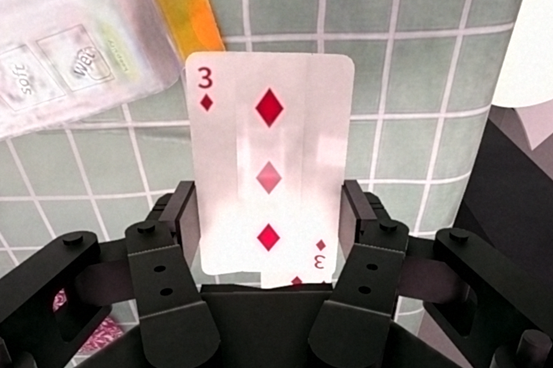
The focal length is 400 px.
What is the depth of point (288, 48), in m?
0.222
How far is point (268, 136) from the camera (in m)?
0.145
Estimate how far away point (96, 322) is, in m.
0.113
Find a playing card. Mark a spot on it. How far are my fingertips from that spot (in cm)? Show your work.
Where the fingertips would meet: pixel (269, 205), depth ≈ 15.9 cm
Playing card: pixel (282, 122), depth ≈ 14.2 cm
Ahead = object depth - fingertip depth = 14.2 - 15.9 = -1.7 cm
Right of the fingertips ≈ 0.5 cm
Down from the fingertips ≈ -2.9 cm
Total distance = sqrt(ahead^2 + right^2 + down^2) = sqrt((-1.7)^2 + 0.5^2 + (-2.9)^2) = 3.4 cm
